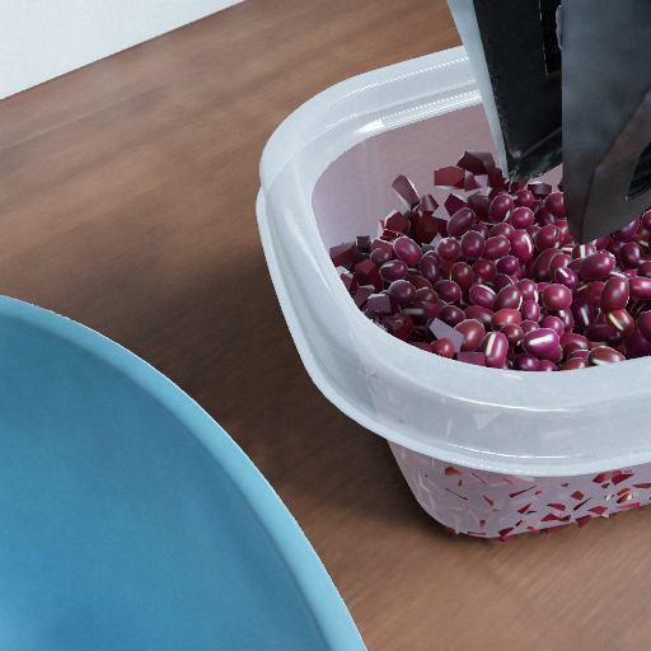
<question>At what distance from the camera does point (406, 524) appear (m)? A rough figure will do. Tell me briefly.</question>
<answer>Estimated at 0.17 metres.</answer>
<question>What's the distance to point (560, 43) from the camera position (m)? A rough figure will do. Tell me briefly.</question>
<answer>About 0.09 metres from the camera.</answer>
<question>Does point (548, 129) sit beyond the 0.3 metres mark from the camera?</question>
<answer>No.</answer>
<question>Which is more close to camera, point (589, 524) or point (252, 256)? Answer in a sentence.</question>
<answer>Point (589, 524) sits closer.</answer>
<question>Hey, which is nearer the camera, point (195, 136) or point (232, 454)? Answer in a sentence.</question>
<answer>I'd say point (232, 454).</answer>
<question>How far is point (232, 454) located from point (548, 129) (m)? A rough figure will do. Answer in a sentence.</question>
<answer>It comes to 0.11 metres.</answer>
